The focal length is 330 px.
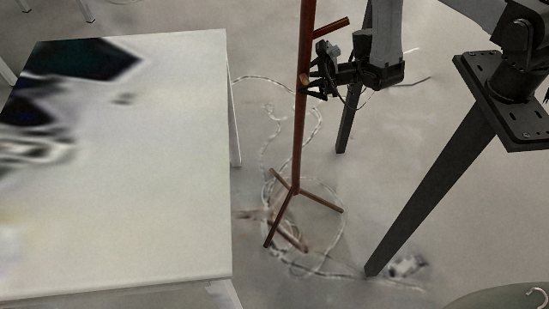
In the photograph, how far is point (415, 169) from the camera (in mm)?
1644

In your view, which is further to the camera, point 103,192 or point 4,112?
point 4,112

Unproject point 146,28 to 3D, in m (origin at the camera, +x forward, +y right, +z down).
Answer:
(2.361, -0.916, -0.898)

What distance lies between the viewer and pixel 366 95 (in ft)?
6.380

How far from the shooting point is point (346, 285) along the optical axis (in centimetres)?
133.0

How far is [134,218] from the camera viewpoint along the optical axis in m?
0.704

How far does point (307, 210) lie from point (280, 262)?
0.267 meters

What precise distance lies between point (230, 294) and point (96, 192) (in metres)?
0.397

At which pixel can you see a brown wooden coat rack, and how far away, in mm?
(305, 33), 750 mm

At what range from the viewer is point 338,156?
1695 millimetres

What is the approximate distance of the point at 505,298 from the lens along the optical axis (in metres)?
0.872

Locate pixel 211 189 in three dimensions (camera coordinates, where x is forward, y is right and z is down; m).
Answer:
(0.743, -0.142, 0.078)

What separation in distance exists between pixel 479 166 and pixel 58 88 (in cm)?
180.0

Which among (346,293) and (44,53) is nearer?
(44,53)

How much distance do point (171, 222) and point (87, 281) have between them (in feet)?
0.604

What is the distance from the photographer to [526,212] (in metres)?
1.502

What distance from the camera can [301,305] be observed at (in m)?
1.290

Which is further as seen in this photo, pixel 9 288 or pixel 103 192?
pixel 103 192
